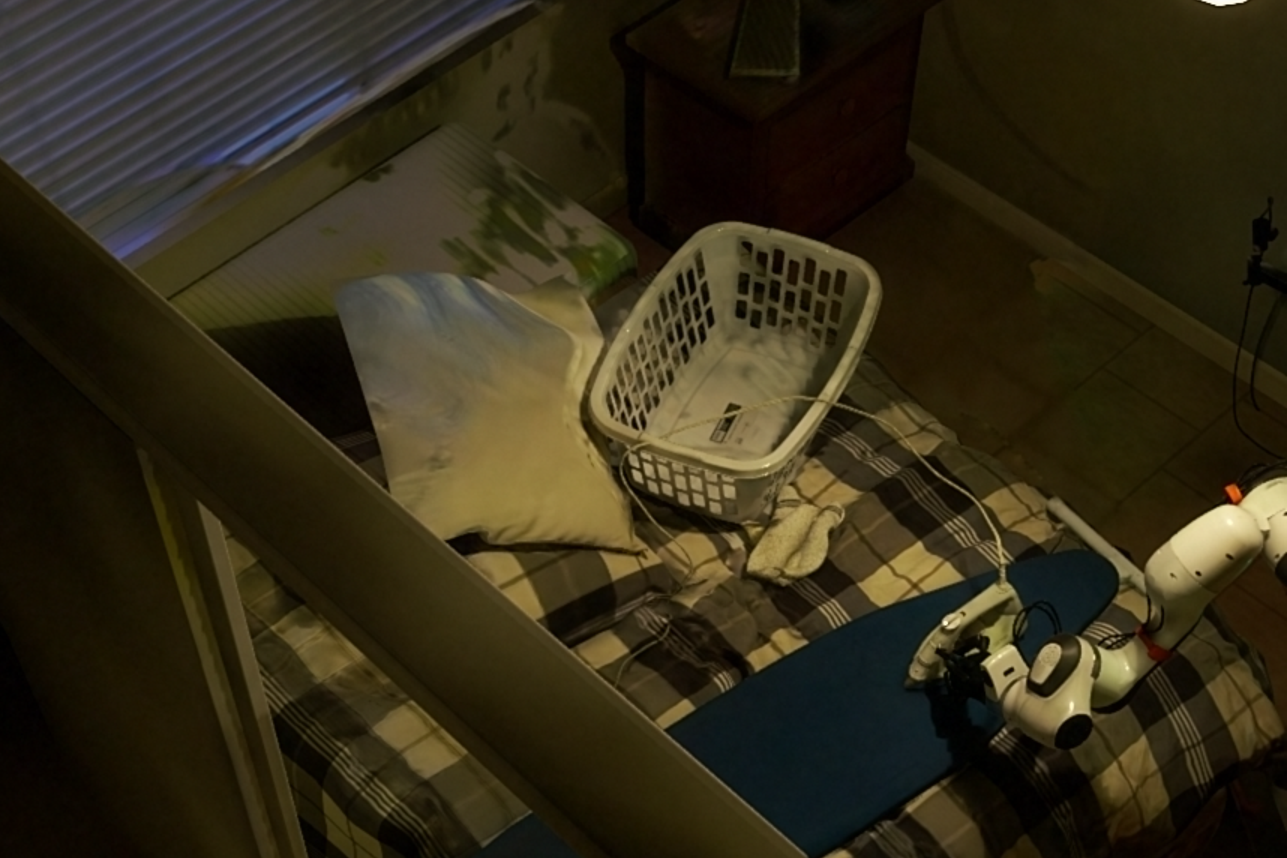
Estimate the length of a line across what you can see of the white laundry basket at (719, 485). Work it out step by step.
Physical size: about 58.1 cm
Opposite edges: (653, 496), (801, 237)
Size in the image = sqrt((801 - 653)^2 + (496 - 237)^2) = 298 px
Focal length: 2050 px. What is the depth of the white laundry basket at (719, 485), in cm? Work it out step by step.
Depth = focal length * physical size / size in the image = 2050 * 58.1 / 298 = 399.7 cm
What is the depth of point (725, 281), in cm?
409.7
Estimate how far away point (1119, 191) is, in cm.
487.9
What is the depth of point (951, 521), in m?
3.84
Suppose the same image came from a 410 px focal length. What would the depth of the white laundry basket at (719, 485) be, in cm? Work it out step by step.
Depth = focal length * physical size / size in the image = 410 * 58.1 / 298 = 79.9 cm
